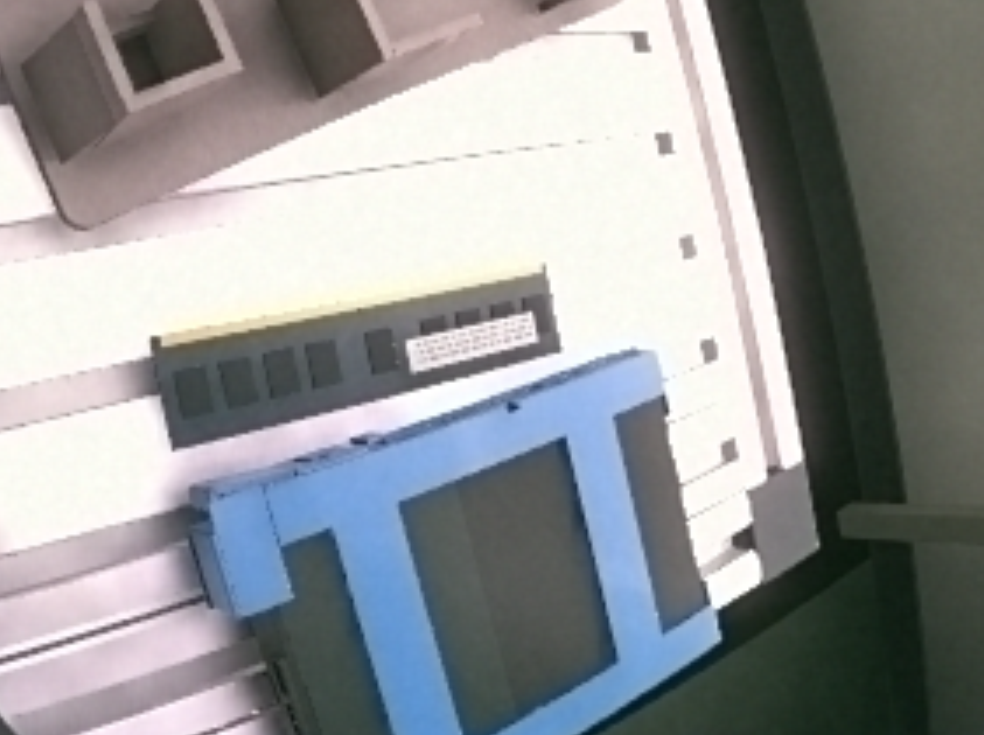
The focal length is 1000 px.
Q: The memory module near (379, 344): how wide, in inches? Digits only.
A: 1.1
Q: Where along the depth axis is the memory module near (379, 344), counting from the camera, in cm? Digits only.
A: 28.2
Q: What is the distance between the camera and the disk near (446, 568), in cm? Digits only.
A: 26.2
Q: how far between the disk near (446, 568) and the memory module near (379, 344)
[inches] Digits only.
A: 2.6
